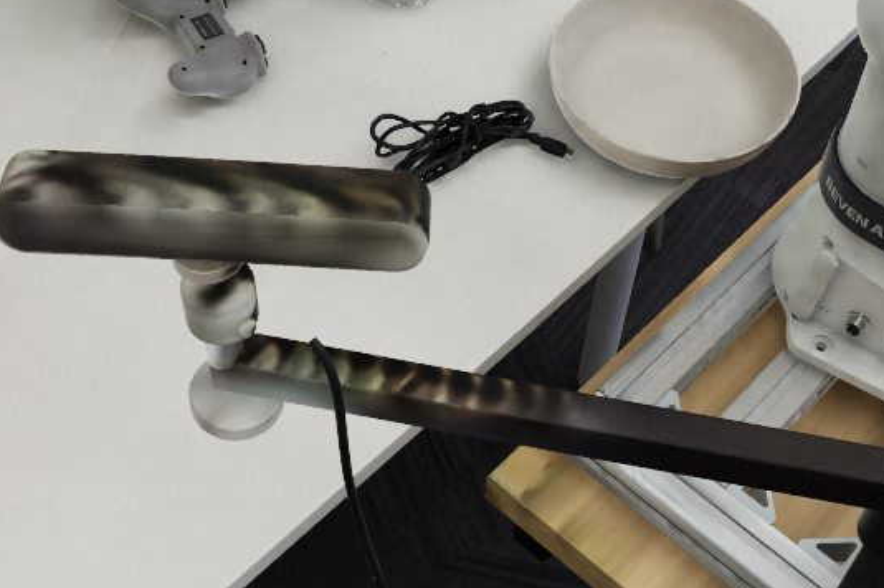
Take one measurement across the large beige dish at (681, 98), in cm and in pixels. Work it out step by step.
Real span ≈ 21.8 cm
Opposite edges: (550, 78), (800, 78)
Apparent span = 800 − 550 = 250 px
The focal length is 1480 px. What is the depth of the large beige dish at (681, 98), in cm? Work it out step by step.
Depth = focal length × real span ÷ apparent span = 1480 × 21.8 ÷ 250 = 129.1 cm
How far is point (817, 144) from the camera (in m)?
2.285
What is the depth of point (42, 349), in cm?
109.2
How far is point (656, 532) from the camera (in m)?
1.006
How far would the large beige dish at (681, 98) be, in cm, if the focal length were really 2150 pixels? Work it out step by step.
Depth = focal length × real span ÷ apparent span = 2150 × 21.8 ÷ 250 = 187.5 cm
